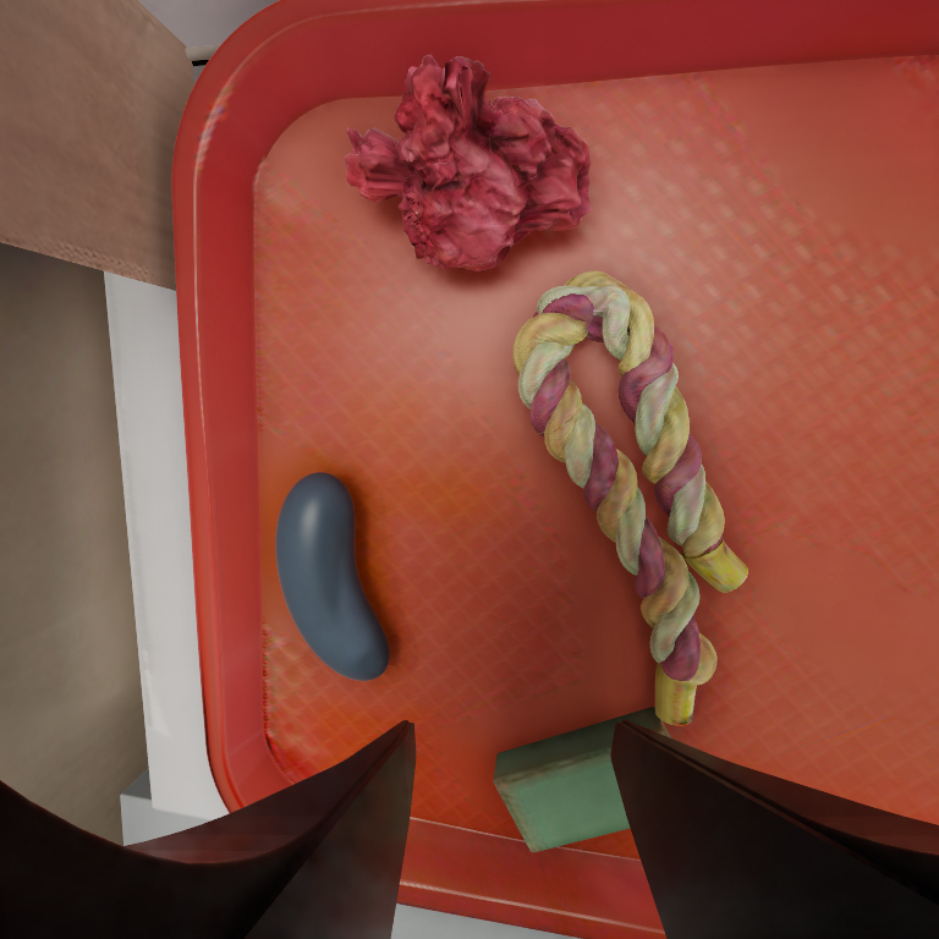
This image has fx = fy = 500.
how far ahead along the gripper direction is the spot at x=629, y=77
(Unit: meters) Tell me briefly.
The spot at x=629, y=77 is 0.100 metres ahead.
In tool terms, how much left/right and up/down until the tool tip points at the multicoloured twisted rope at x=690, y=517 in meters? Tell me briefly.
The offset is 0.055 metres right and 0.027 metres up.
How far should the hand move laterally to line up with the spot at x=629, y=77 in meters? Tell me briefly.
0.036 metres right, roughly.
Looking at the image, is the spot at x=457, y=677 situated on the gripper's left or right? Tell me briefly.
Confirmed: left.
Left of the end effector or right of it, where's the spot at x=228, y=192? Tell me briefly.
Pretty sure it's left.
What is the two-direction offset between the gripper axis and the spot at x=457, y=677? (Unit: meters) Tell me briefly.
Move the gripper 0.014 metres left and 0.044 metres down.
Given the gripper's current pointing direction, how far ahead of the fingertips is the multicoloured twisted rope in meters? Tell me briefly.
About 0.051 metres along the axis.
